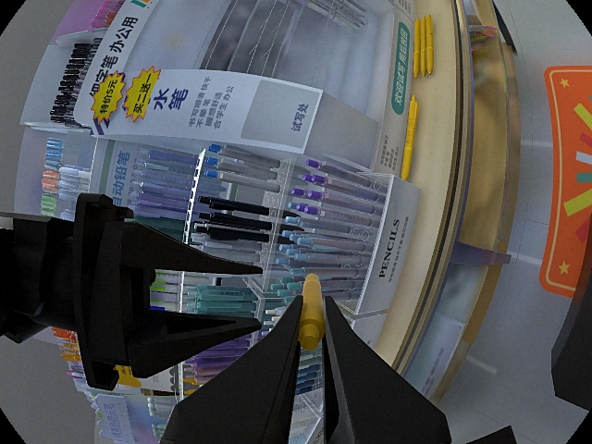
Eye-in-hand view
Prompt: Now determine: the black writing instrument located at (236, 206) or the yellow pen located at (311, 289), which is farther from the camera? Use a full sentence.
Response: Between the black writing instrument located at (236, 206) and the yellow pen located at (311, 289), the greater distance from the camera belongs to the black writing instrument.

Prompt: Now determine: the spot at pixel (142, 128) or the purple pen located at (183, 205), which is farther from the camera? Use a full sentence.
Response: Between the spot at pixel (142, 128) and the purple pen located at (183, 205), the greater distance from the camera belongs to the purple pen located at (183, 205).

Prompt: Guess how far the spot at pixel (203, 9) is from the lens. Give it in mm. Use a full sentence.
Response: Measured from the camera, the spot at pixel (203, 9) is 310 millimeters away.

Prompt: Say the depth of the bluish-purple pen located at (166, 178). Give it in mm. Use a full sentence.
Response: The range from the camera to the bluish-purple pen located at (166, 178) is 289 millimeters.

